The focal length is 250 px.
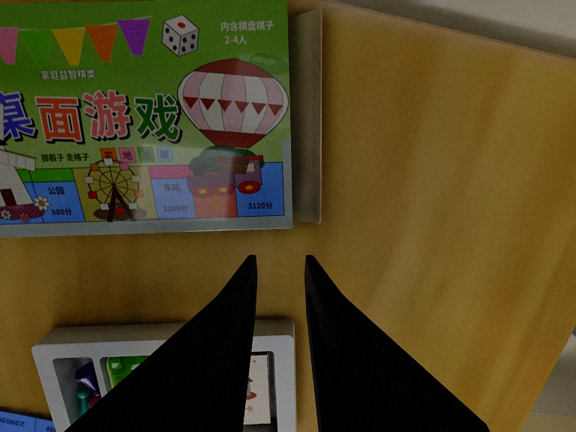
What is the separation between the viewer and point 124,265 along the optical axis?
177mm

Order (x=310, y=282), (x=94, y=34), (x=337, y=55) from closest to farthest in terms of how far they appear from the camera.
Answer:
(x=310, y=282)
(x=94, y=34)
(x=337, y=55)

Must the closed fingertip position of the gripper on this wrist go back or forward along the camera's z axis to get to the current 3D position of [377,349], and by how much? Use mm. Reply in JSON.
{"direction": "back", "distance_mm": 58}

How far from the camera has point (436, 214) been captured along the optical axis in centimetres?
17.4

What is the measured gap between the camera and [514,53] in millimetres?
151

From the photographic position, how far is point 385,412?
0.134 ft

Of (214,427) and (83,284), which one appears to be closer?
(214,427)

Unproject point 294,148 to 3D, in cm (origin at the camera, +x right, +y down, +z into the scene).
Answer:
(0.4, -4.2, 15.7)

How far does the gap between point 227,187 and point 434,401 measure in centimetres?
12.4

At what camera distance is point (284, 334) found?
174 mm

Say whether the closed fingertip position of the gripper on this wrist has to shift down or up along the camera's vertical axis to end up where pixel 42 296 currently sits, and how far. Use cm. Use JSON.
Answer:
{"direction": "down", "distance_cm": 3.6}

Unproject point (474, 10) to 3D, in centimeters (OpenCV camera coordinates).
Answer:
(10.8, -11.9, 14.6)

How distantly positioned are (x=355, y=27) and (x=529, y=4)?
0.090m

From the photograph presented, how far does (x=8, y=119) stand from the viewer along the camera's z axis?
0.431 ft

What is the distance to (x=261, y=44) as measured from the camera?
125 millimetres

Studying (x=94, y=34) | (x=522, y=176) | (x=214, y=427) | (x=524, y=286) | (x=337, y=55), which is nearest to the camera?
(x=214, y=427)

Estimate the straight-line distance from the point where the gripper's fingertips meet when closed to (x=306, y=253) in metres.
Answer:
0.069

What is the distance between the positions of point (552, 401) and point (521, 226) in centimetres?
108.7

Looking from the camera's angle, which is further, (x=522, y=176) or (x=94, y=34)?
(x=522, y=176)

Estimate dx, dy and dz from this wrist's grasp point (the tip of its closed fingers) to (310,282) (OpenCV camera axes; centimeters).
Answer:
(1.1, 0.2, -2.1)

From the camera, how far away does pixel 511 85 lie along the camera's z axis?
0.509ft

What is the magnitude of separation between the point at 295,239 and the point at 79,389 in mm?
201

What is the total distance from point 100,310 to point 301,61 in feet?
0.719

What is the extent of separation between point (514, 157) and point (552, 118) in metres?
0.031

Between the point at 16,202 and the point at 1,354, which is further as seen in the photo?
the point at 1,354

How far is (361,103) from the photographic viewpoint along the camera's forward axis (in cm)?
15.5

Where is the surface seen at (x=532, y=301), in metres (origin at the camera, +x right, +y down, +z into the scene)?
(0.187, 0.065, 0.192)
